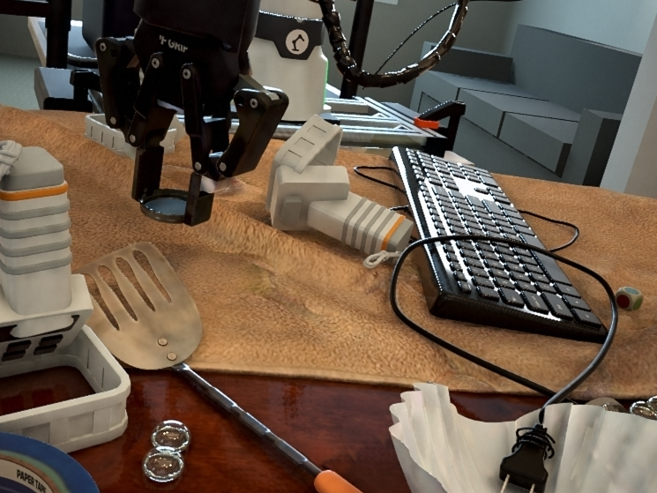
Checking: how far is the point at column 24, row 454 from the power cord at column 526, row 472 in mm? 230 millimeters or so.
the depth at the glass bead at column 166, row 459 in mm? 328 millimeters from the camera.
Please tell me the depth of the metal spatula at column 173, row 334 as seen from the camera. Answer in mm. Close to 423 millimeters.
What's the z-distance of the power cord at column 526, row 472 from the camera in mm? Its depth is about 353 millimeters.
Depth check: which is nearer the camera, the point at column 575, row 434 or the point at column 139, row 134? That's the point at column 575, row 434.
depth from camera for the point at column 24, row 454
Answer in mm. Looks like 286 millimeters.
